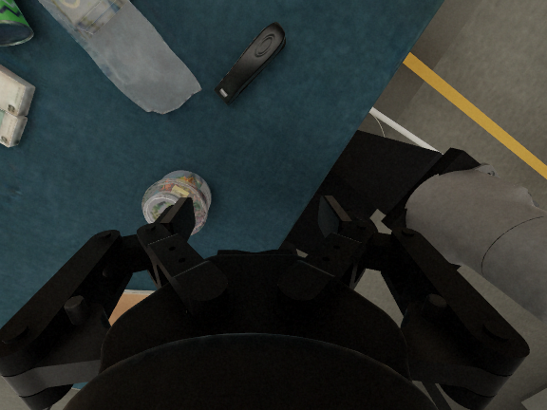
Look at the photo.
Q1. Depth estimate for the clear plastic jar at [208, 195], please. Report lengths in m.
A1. 0.381 meters.

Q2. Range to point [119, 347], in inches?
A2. 2.1 inches.

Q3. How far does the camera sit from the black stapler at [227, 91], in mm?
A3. 305 millimeters.

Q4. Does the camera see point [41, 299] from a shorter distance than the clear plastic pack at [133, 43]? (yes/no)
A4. Yes.

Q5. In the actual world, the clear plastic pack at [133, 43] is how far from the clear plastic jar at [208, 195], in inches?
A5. 9.1 inches.

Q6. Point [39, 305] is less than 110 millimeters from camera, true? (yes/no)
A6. Yes.

